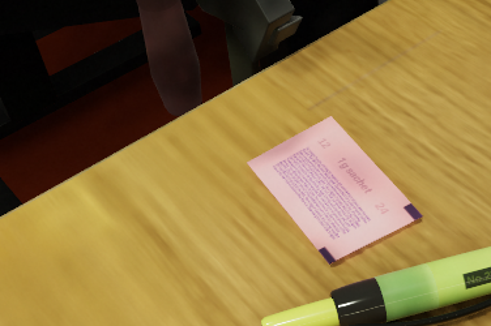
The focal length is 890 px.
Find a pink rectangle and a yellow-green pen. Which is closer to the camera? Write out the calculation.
Pink rectangle: pixel (328, 170), depth ~ 29.1 cm
Yellow-green pen: pixel (427, 281), depth ~ 24.6 cm
Depths: 24.6 < 29.1
Answer: yellow-green pen
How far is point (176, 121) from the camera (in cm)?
31.5
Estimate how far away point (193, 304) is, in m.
0.261
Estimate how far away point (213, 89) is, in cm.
152.0
